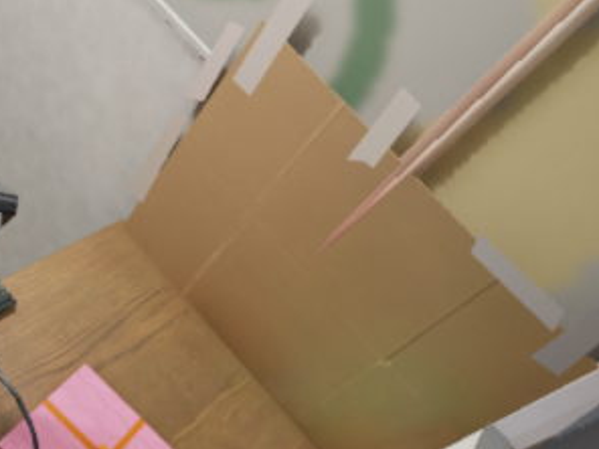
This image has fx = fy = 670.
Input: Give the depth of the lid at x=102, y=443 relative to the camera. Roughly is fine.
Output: Around 1.1 m.
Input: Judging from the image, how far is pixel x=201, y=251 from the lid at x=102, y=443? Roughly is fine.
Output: About 0.5 m.
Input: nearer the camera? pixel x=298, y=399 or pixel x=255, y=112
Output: Pixel x=255, y=112 sits closer.
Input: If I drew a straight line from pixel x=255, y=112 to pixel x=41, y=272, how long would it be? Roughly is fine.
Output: Approximately 0.5 m.
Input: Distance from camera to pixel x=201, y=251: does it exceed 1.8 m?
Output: no
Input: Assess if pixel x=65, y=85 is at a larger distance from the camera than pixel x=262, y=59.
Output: yes
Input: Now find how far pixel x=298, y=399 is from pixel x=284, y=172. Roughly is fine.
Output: Around 0.5 m, point to point.
